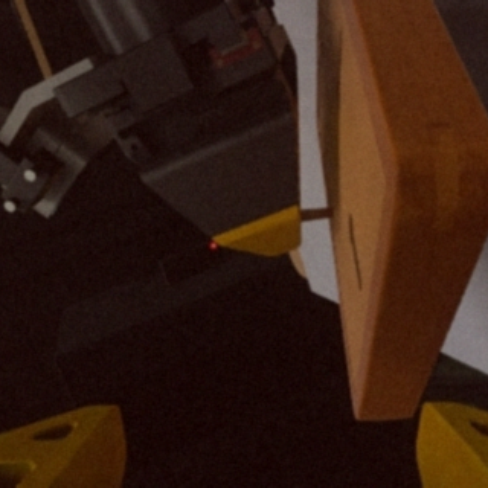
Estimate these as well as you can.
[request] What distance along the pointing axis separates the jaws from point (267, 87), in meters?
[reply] 0.110 m
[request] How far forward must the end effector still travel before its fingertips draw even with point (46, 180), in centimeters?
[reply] 11.8 cm
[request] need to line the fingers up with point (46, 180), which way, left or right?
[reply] left
